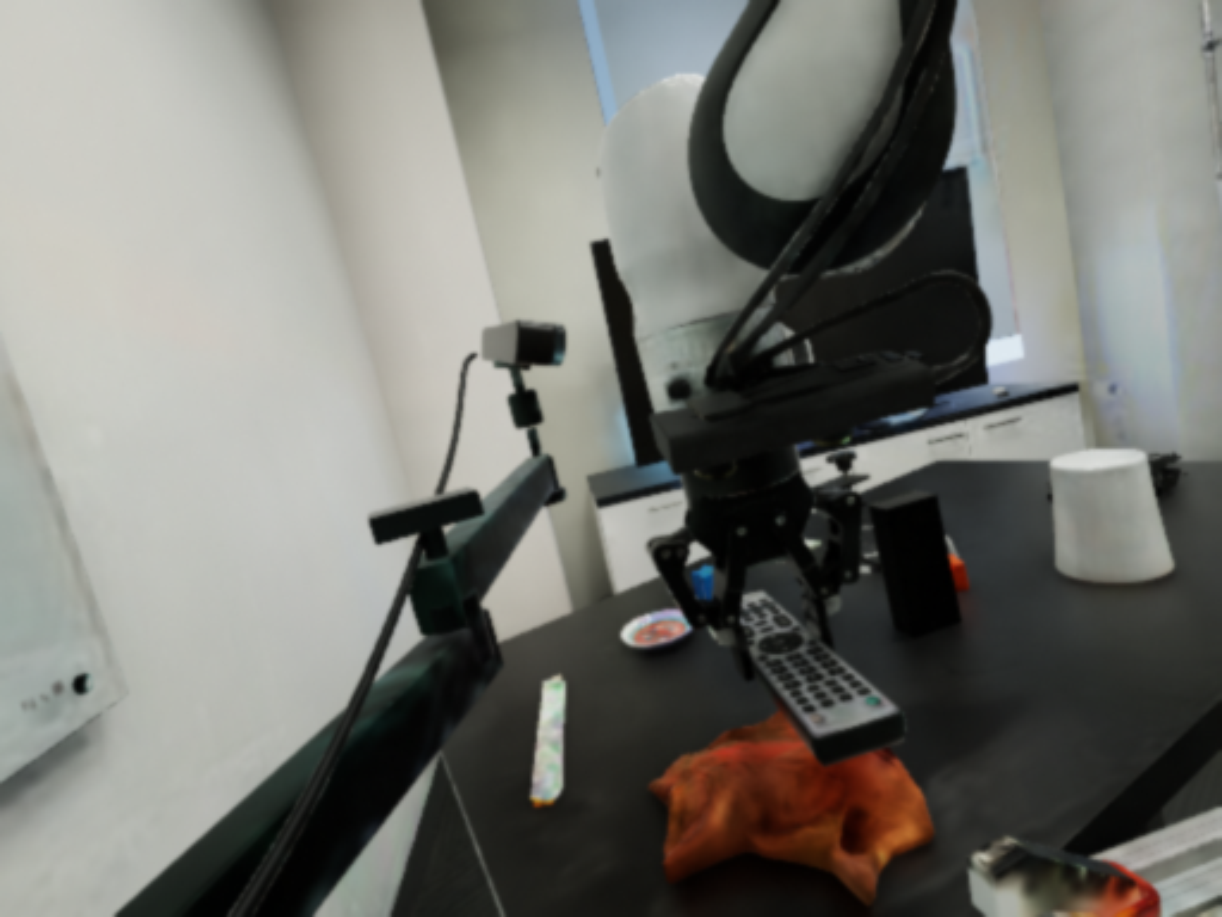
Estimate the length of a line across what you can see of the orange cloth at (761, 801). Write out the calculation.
Physical size ≈ 17.8 cm
Endpoints: (649, 789), (930, 819)
Apparent size = sqrt((930 - 649)^2 + (819 - 789)^2) = 283 px
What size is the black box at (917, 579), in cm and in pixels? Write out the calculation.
Physical size ≈ 13.1 cm
Endpoints: (901, 494), (928, 632)
Apparent size = sqrt((928 - 901)^2 + (632 - 494)^2) = 141 px
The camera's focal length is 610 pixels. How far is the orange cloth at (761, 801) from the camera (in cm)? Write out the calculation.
Depth = focal length * physical size / apparent size = 610 * 17.8 / 283 = 38.4 cm
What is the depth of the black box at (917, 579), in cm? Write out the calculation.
Depth = focal length * physical size / apparent size = 610 * 13.1 / 141 = 56.7 cm
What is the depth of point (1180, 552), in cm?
59.3
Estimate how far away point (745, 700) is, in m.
0.528
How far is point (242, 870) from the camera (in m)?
0.136
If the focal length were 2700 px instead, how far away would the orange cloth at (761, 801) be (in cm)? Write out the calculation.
Depth = focal length * physical size / apparent size = 2700 * 17.8 / 283 = 169.8 cm
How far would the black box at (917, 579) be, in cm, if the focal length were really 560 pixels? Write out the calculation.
Depth = focal length * physical size / apparent size = 560 * 13.1 / 141 = 52.0 cm
